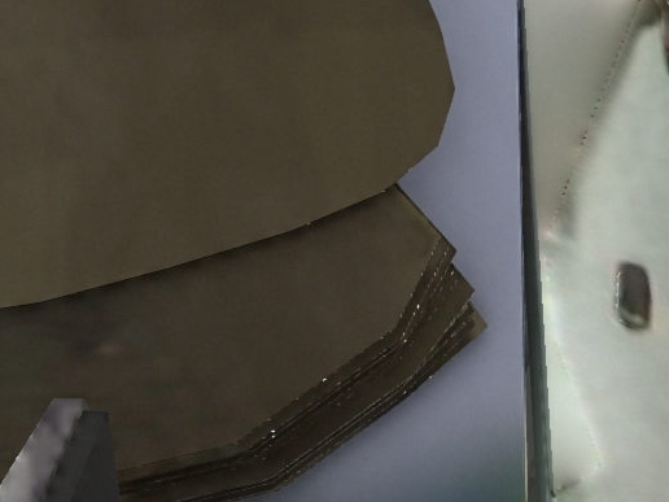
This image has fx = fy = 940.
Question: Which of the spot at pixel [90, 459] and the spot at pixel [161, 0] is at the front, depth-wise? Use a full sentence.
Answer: In the depth comparison of the spot at pixel [90, 459] and the spot at pixel [161, 0], the closer one is the spot at pixel [90, 459].

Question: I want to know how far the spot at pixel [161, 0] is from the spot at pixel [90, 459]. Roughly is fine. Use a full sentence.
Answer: The spot at pixel [161, 0] and the spot at pixel [90, 459] sit about 0.37 m from each other.

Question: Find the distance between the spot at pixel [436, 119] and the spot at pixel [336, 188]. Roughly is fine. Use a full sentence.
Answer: The distance separating the spot at pixel [436, 119] and the spot at pixel [336, 188] is roughly 0.06 m.

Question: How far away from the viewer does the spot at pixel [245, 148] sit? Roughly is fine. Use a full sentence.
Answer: The spot at pixel [245, 148] lies at roughly 0.42 m from the camera.

